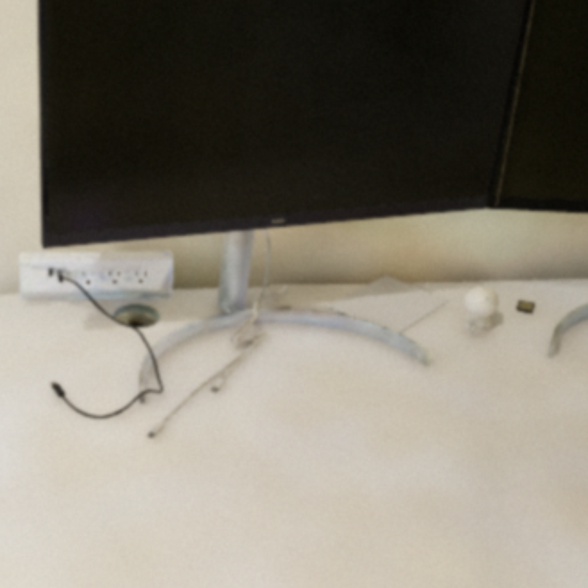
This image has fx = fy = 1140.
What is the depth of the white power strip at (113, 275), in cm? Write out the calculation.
Real size ~ 22.1 cm
Edges: (19, 277), (173, 275)
Size in pixels = sqrt((173 - 19)**2 + (277 - 275)**2) = 154 px
Distance = focal length * real size / size in pixels = 1140 * 22.1 / 154 = 163.6 cm
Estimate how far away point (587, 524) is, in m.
1.294
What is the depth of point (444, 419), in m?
1.458
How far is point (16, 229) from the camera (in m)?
1.664
